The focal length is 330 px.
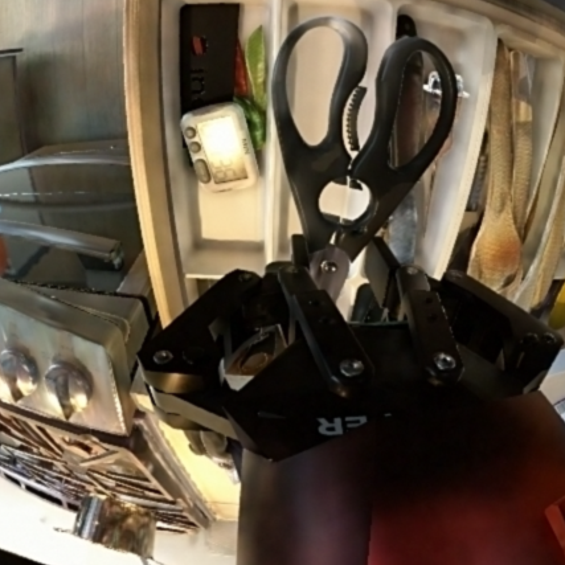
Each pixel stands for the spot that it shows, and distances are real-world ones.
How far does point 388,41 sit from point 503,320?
22.5 centimetres

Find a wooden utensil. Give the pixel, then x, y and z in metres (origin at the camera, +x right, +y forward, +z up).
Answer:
(540, 295), at (0.348, 0.351, -0.031)

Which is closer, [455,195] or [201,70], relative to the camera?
[201,70]

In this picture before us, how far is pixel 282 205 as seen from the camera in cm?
33.3

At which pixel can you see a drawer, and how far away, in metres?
[552,4], 0.112 metres

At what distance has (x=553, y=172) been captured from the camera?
11.82 inches

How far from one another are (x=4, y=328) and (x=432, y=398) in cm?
36.6

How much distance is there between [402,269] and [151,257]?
22.1 cm

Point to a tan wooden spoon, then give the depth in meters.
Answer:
(498,266), 0.320 meters

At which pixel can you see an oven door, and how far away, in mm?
[97,162], 573 mm

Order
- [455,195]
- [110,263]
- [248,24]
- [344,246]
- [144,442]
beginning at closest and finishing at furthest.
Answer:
[344,246] → [248,24] → [455,195] → [144,442] → [110,263]

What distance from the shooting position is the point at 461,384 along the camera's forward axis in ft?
0.24

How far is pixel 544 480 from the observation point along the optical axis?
1.11 inches

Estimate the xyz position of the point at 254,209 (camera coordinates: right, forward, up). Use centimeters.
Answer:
(-2.9, 33.7, 7.6)

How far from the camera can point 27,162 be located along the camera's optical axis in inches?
22.22

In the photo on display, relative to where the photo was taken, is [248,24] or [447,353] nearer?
[447,353]

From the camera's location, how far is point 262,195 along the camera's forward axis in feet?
1.07

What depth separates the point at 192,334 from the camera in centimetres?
9.1

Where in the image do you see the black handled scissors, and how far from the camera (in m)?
(392,189), 0.141 m

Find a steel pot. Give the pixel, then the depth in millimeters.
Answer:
(103, 525), 411 millimeters

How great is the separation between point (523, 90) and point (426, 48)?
0.789 ft

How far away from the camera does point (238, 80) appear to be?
250mm

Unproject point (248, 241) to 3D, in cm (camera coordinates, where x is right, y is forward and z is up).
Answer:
(-3.8, 36.2, 4.5)
